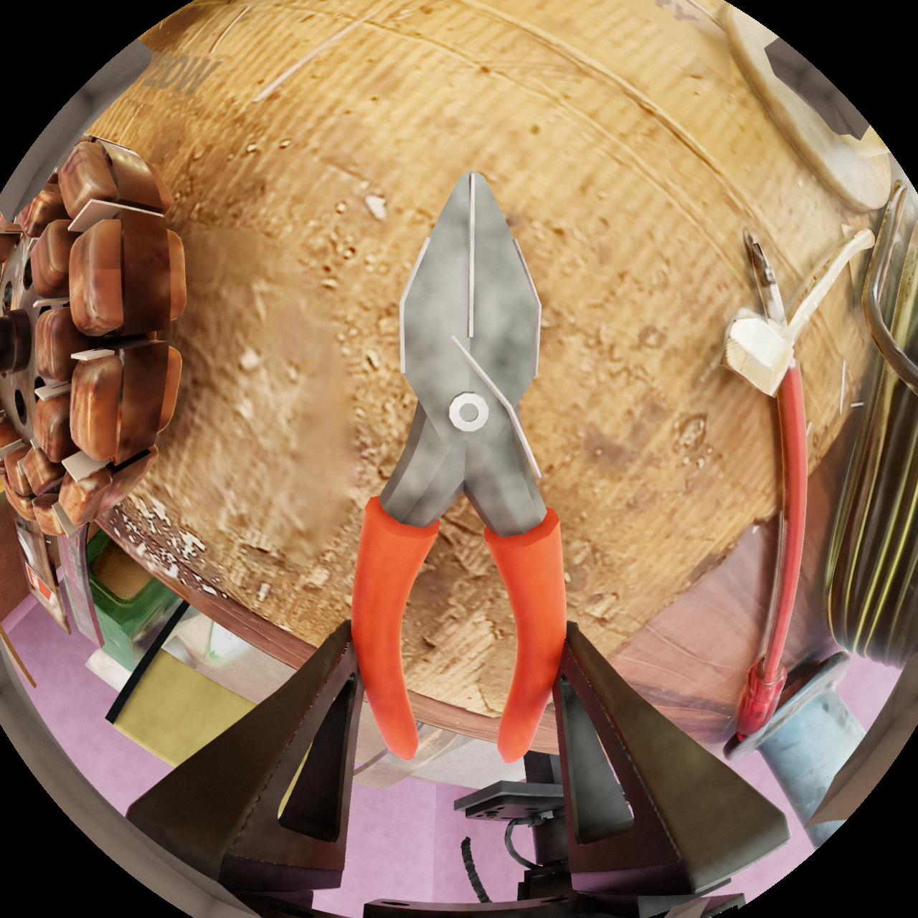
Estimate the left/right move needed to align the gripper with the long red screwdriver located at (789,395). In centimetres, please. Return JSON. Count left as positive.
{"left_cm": -12}

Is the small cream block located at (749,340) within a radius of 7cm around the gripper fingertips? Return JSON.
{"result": false}

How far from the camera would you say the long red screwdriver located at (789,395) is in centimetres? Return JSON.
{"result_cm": 9}

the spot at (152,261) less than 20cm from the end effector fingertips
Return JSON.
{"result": true}

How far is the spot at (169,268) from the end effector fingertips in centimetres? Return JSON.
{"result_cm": 12}

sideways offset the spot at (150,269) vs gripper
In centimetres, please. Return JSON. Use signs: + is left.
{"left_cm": 7}

